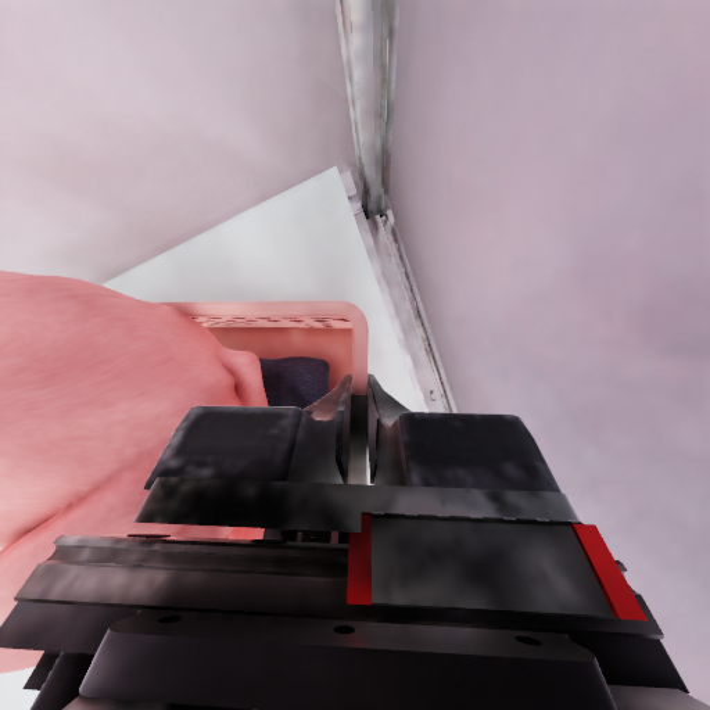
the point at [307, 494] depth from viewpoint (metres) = 0.027
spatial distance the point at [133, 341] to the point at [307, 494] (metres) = 0.108
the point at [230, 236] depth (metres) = 0.214
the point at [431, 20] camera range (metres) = 0.077
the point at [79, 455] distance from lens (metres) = 0.062
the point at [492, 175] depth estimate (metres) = 0.073
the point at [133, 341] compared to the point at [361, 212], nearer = point at [133, 341]
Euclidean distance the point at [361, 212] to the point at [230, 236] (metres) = 0.138
